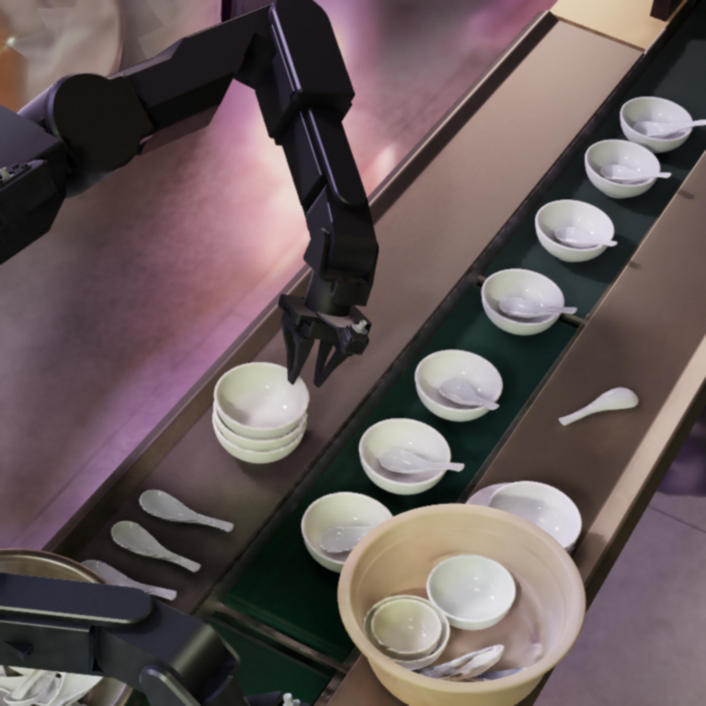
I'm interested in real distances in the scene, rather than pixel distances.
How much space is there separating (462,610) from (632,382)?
497mm

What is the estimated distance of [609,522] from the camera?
2.30 m

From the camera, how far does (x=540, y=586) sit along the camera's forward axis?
2.14m

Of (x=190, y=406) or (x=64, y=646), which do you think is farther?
(x=190, y=406)

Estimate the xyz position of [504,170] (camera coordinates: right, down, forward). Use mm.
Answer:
(229, -277, 2811)

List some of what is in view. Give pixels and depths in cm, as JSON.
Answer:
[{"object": "white spoon", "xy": [622, 177], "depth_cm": 286.5}, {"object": "white bowl", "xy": [493, 589], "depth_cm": 217.4}]

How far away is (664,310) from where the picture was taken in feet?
8.59

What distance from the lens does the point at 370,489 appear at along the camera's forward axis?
235.8cm

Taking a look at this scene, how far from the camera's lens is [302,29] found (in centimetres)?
232.0

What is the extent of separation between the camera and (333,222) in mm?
2201

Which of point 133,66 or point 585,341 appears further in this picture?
point 585,341

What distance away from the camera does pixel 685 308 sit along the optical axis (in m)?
2.63

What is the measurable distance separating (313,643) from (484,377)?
49.1cm

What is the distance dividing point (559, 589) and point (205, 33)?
798mm

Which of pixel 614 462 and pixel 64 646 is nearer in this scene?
pixel 64 646

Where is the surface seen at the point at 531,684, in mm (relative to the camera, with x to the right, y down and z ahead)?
(197, 365, 2041)

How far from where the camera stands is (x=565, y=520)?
2.26 meters

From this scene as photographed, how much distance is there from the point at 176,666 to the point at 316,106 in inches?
35.51
